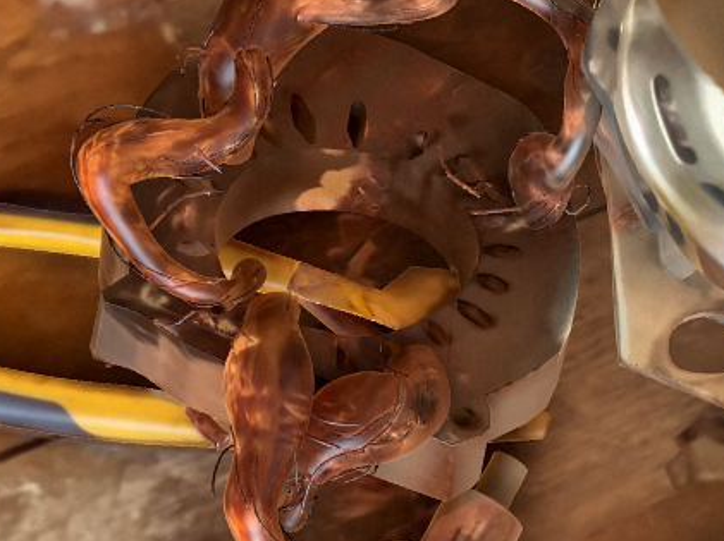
(1) From this vantage point, how far off is the brown stator core at (293, 95)? Roughly is fine.
Solution: Approx. 0.99 m.
(2) What's the z-distance of pixel (193, 117) from the camera? Roughly is fine.
Solution: Approx. 0.98 m.
(3) How far into the scene is pixel (621, 76), counting from the camera? Roughly is fine.
Solution: Approx. 0.93 m.
(4) Depth reading at pixel (124, 358)? Roughly is fine.
Solution: Approx. 0.96 m.
(5) how far apart the brown stator core at (293, 95) and pixel (644, 124)
Roughly is fine.
Solution: Approx. 0.10 m.
(6) Give me the range from the camera to pixel (220, 98). Roughly is fine.
Solution: Approx. 0.94 m.
(7) Give me the depth of pixel (406, 469). Roughly is fine.
Solution: Approx. 0.95 m.
(8) Find the depth of pixel (644, 124). Roughly is fine.
Solution: Approx. 0.93 m.
